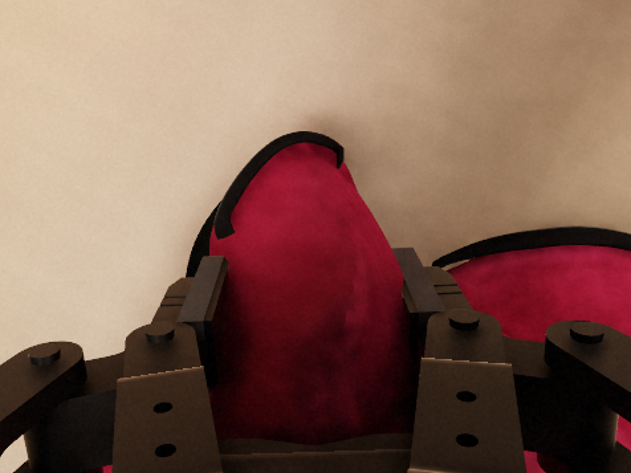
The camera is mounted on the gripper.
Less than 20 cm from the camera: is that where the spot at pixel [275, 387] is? yes
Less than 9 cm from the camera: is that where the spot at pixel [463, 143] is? no
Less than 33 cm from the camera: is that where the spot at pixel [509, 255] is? yes
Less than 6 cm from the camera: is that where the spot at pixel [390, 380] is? no
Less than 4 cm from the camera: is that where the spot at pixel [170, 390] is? no
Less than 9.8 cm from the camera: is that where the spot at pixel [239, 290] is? no
